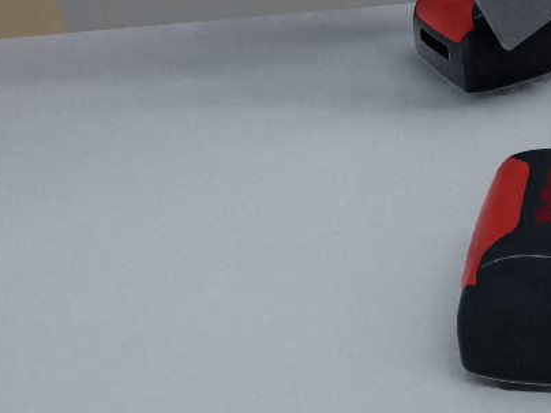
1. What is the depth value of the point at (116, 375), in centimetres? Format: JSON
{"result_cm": 21.5}
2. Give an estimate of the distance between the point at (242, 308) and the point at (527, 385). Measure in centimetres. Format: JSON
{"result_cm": 7.4}
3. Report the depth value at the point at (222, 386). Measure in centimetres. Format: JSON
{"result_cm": 20.4}
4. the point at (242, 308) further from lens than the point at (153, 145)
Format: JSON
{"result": false}
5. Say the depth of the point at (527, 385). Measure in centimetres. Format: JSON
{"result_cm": 18.4}
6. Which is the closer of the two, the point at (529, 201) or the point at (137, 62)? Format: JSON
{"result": "point at (529, 201)"}
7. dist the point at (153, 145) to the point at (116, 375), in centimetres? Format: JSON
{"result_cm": 12.6}
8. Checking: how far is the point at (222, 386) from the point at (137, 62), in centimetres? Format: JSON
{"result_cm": 23.5}
